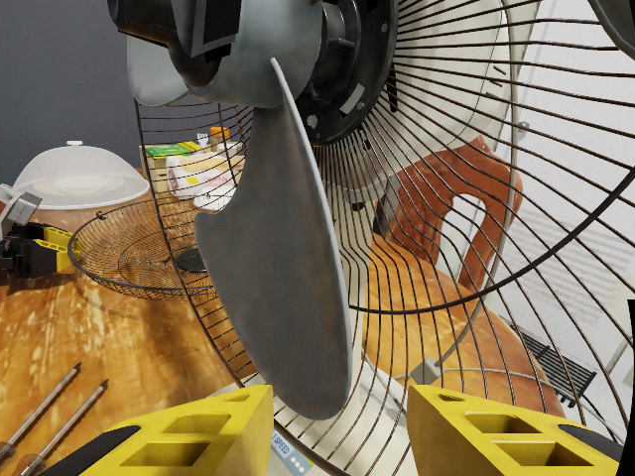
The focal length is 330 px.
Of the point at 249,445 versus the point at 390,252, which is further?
the point at 390,252

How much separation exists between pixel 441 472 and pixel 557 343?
199.5 cm

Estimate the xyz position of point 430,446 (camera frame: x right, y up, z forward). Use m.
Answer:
(0.026, -0.048, 0.074)

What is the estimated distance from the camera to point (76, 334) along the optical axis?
0.467 meters

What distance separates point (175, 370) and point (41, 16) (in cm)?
154.9

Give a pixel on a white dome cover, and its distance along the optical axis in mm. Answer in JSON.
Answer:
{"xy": [64, 178], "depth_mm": 871}

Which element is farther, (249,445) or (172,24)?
(172,24)

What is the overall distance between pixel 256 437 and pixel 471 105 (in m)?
0.222

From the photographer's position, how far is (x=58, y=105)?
136.2cm

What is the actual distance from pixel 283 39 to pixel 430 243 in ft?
2.312

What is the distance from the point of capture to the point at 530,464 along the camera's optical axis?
0.187 ft

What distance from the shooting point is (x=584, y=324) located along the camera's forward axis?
1.500 meters

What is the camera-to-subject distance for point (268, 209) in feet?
0.609

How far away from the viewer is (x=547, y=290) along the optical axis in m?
1.590

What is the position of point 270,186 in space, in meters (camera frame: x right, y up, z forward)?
(-0.026, 0.029, 0.182)

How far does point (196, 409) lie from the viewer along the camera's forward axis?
7.1cm

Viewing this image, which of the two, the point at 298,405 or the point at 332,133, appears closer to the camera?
the point at 298,405

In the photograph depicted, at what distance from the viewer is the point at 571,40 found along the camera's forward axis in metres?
1.340
